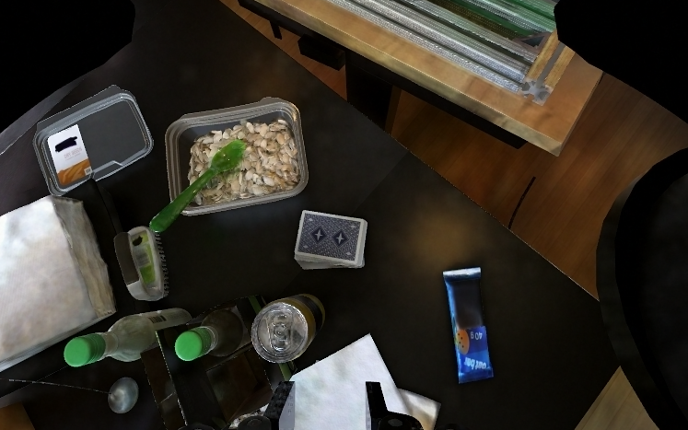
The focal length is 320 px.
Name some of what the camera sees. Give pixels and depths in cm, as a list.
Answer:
- blue snack packet [467,338]: 41.5 cm
- clear plastic container [89,133]: 50.5 cm

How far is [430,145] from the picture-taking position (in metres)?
1.264

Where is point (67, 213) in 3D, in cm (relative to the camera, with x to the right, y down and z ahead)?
(-35.3, -0.2, 41.4)

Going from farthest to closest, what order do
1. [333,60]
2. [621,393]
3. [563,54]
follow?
[621,393] > [333,60] > [563,54]

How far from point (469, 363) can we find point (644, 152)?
134.1cm

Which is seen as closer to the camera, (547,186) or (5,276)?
(5,276)

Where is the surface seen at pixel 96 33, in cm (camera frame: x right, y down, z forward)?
(-1.0, -0.8, 1.4)

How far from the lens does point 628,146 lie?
1232 millimetres

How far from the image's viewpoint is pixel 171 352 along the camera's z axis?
29.3 centimetres

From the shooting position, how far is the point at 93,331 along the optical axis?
1.374ft

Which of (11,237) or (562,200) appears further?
(562,200)

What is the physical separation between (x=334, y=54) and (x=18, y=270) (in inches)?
19.89

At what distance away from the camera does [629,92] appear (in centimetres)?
127.4

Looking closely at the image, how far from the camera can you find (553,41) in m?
0.417

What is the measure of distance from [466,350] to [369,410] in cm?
32.9

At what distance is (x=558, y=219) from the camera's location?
119.0cm

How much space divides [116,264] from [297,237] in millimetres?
244

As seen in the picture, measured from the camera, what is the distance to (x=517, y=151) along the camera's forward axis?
1246 millimetres
